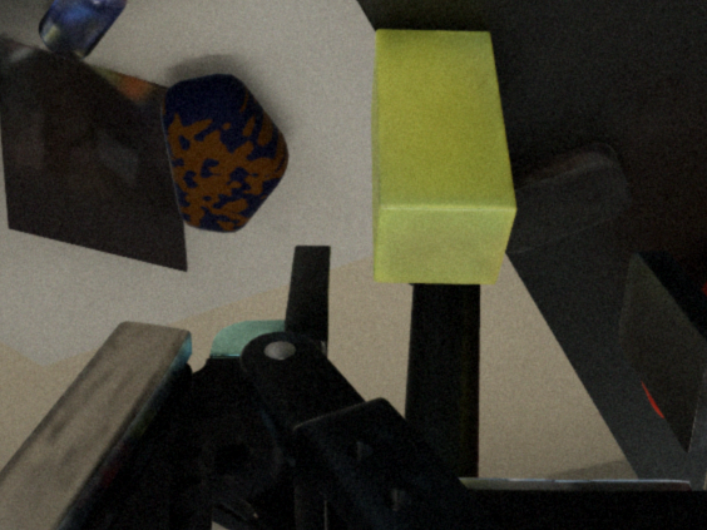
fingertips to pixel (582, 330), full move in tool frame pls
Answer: 6.7 centimetres right; 9.3 centimetres down; 13.2 centimetres forward.
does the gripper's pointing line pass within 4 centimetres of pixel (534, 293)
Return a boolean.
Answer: False
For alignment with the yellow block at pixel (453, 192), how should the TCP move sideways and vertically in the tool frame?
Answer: 0.3 centimetres left; 1.2 centimetres up.
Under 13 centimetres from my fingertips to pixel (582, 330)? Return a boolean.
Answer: False
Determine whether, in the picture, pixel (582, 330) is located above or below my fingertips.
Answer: Below.
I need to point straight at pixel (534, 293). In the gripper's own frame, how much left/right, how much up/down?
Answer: 4.4 centimetres right; 7.0 centimetres down.
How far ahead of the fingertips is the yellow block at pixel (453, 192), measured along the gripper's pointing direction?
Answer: 1.5 centimetres.
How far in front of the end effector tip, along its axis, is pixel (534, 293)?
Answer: 12.0 centimetres.
